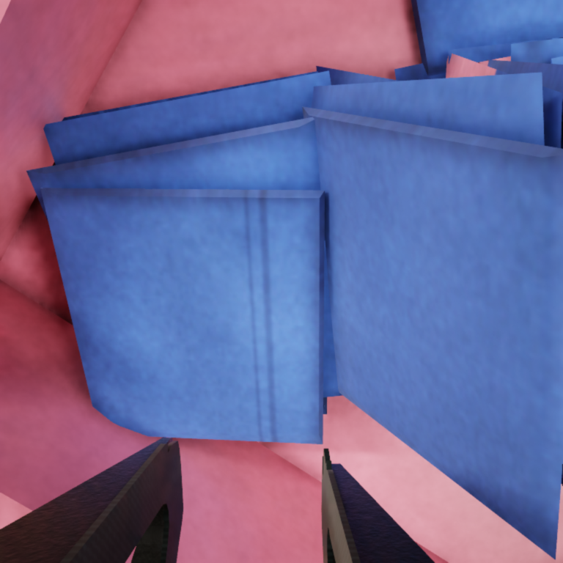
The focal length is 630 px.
**If I'm looking through this camera, how far away is the spot at (311, 76)? (in centimeters) Use a full sentence.**
Measured from the camera, the spot at (311, 76) is 15.7 centimetres away.

**What is the distance between the spot at (267, 309) and the spot at (363, 355), measured point to point? (in centimeters) Use a full sentence.**
In the real scene, the spot at (267, 309) and the spot at (363, 355) are separated by 2.8 centimetres, point to point.

**How far away does the spot at (555, 199) sit from the point where this was shot? (in centimeters) Tell me briefly.**
The depth at the spot at (555, 199) is 9.9 centimetres.

**Please compare the spot at (377, 97) and the spot at (267, 309) and say which is nearer to the camera. Use a full sentence.**
The nearer to the camera, of the spot at (377, 97) and the spot at (267, 309), is the spot at (377, 97).

**From where the camera stands, is the spot at (427, 298) or the spot at (363, 355) closer? Use a full sentence.**
In this photo, of the spot at (427, 298) and the spot at (363, 355), the one closer to the camera is the spot at (427, 298).

**From this vantage point, how far off is the spot at (246, 396)? (in centimeters) Tell me briefly.**
The depth at the spot at (246, 396) is 18.7 centimetres.

**Estimate the real-world distance between the spot at (311, 76) and the spot at (427, 298). (in centimeters) Use a full sentence.**
The vector from the spot at (311, 76) to the spot at (427, 298) has a length of 6.3 centimetres.

